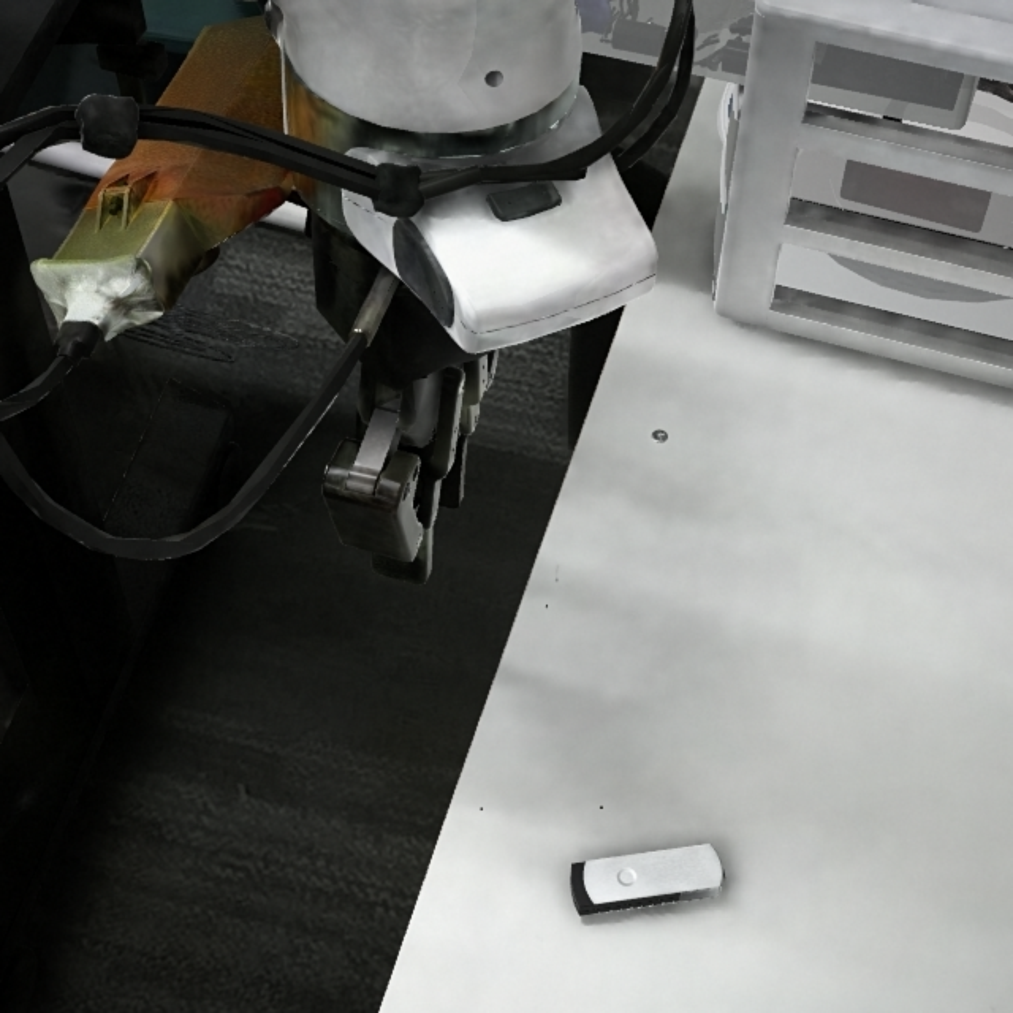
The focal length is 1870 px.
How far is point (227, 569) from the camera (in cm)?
178.1
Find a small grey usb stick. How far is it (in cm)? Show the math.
Position in the image: (668, 866)
Opposite edges: (571, 890), (723, 869)
Size in pixels = √((723 - 571)² + (890 - 869)²) = 153 px
Real size ≈ 5.5 cm
Depth = focal length × real size / size in pixels = 1870 × 5.5 / 153 = 67.2 cm
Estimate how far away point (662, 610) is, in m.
0.753
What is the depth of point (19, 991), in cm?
149.7
